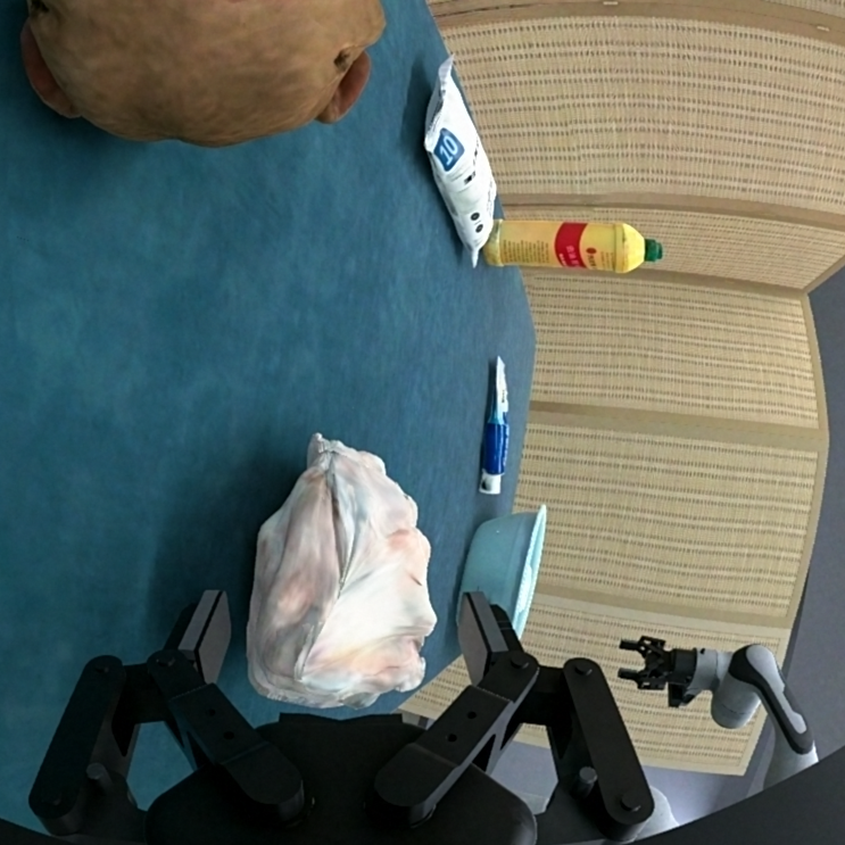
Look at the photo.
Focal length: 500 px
nearest to tool tip (pixel column 208, row 378 vs the white wipes pack located at column 469, row 203) - Pixel column 208, row 378
remaining stroke from fingertips to pixel column 357, row 659 - 1.2 cm
sideways and up-down fingertip shift to pixel column 357, row 659 - Right by 0.6 cm, down by 3.7 cm
tool-frame planar end effector move to pixel column 109, row 309 - Left by 8.1 cm, up by 10.9 cm
remaining fingertip advance to pixel column 109, row 309 - 0.5 cm
